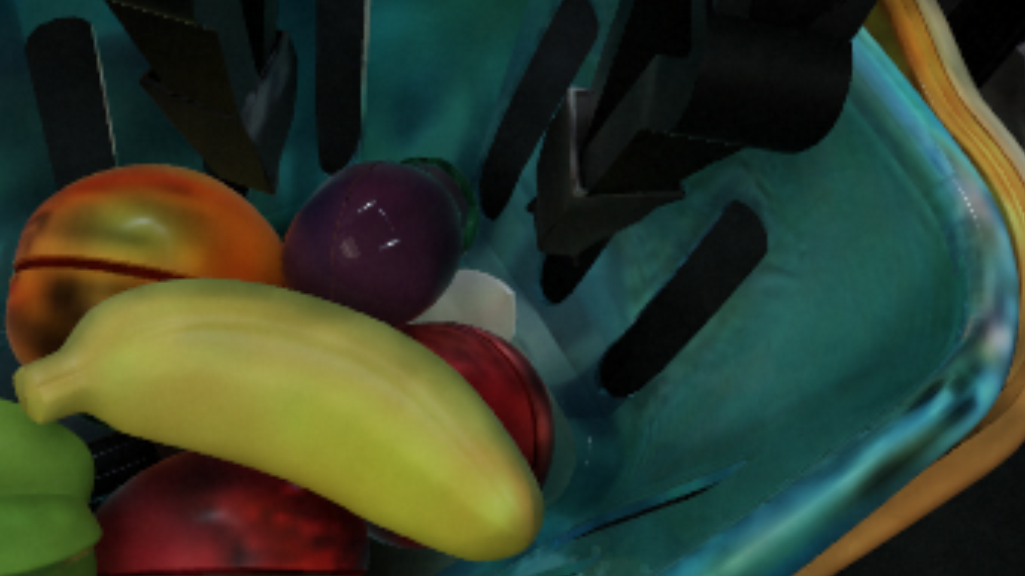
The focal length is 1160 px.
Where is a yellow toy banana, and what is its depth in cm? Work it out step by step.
Pixel: (395, 465)
Edges: (74, 327), (533, 473)
Size in the image = sqrt((533 - 74)**2 + (473 - 327)**2) = 482 px
Physical size ~ 8.5 cm
Distance from the camera = focal length * physical size / size in the image = 1160 * 8.5 / 482 = 20.5 cm
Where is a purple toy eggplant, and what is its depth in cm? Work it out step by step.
Pixel: (429, 213)
Edges: (306, 202), (460, 259)
Size in the image = sqrt((460 - 306)**2 + (259 - 202)**2) = 164 px
Physical size ~ 3.6 cm
Distance from the camera = focal length * physical size / size in the image = 1160 * 3.6 / 164 = 25.5 cm
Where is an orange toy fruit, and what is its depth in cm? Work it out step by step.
Pixel: (107, 207)
Edges: (30, 215), (272, 228)
Size in the image = sqrt((272 - 30)**2 + (228 - 215)**2) = 242 px
Physical size ~ 4.9 cm
Distance from the camera = focal length * physical size / size in the image = 1160 * 4.9 / 242 = 23.5 cm
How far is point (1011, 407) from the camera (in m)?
0.181
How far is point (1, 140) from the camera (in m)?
0.242
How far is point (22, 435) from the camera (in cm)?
20.2
